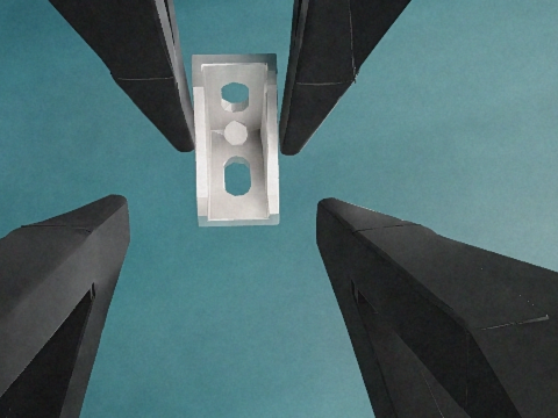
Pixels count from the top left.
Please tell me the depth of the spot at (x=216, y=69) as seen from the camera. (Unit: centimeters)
Approx. 18.4 centimetres
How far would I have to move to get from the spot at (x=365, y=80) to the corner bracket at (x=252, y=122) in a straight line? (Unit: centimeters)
Approx. 12.7 centimetres
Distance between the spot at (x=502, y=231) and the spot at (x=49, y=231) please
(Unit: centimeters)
Approx. 19.3 centimetres
